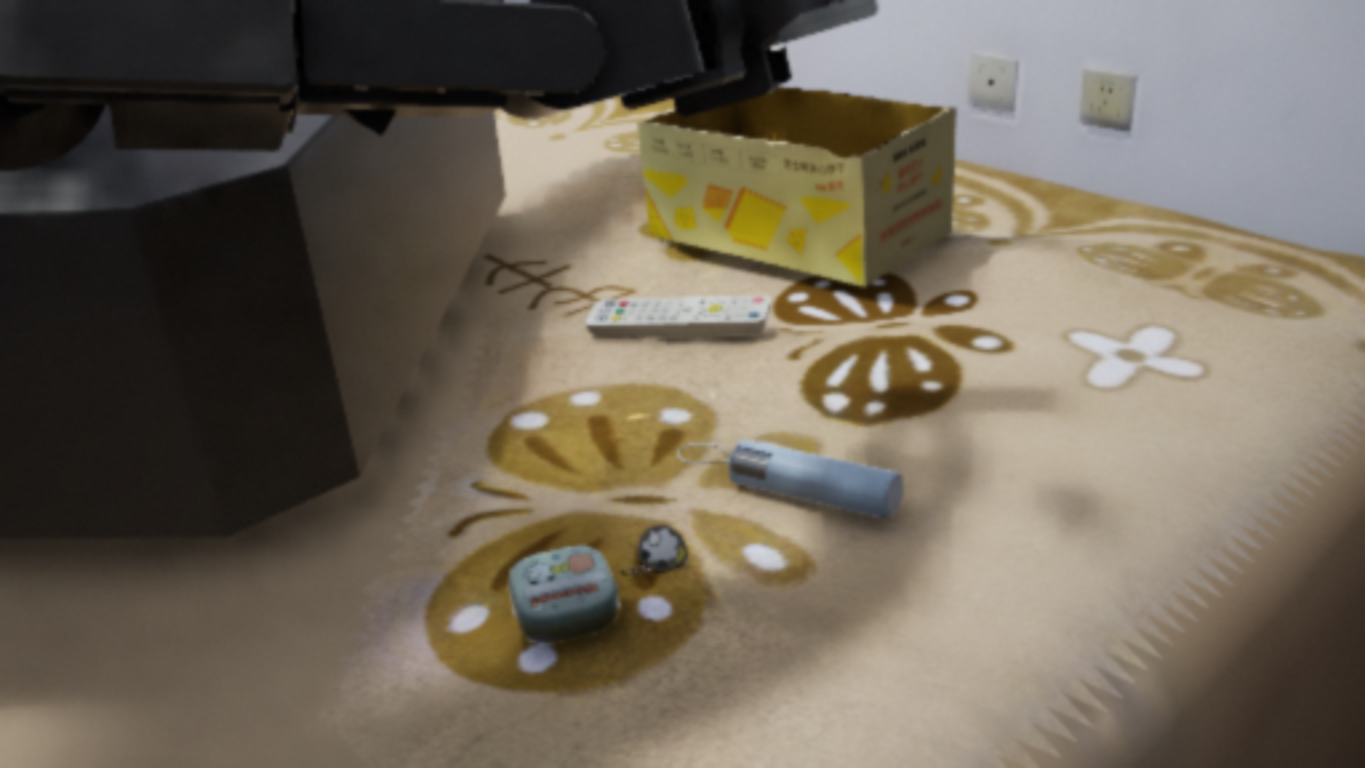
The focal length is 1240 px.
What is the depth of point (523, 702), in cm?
65.3
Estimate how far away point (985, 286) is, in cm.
103.0
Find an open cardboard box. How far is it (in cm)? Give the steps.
Position in the image: (785, 156)
Endpoints: (642, 163), (953, 202)
Size in the image = √((953 − 642)² + (202 − 163)²) = 313 px
Physical size ≈ 28.1 cm
Depth = focal length × physical size / size in the image = 1240 × 28.1 / 313 = 111.3 cm
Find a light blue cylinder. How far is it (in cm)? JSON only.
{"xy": [873, 484], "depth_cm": 75.9}
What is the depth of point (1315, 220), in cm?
181.3
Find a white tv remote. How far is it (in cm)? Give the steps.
Position in the image: (729, 318)
Endpoints: (586, 319), (770, 314)
Size in the image = √((770 − 586)² + (319 − 314)²) = 184 px
Physical size ≈ 15.1 cm
Depth = focal length × physical size / size in the image = 1240 × 15.1 / 184 = 101.8 cm
